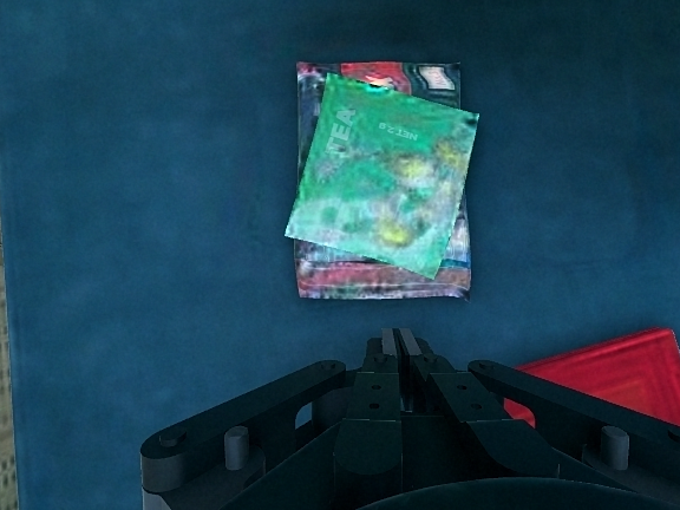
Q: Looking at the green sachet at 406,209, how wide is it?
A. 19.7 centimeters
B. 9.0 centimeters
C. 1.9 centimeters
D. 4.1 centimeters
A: B
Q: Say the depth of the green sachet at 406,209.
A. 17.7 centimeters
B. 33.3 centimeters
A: A
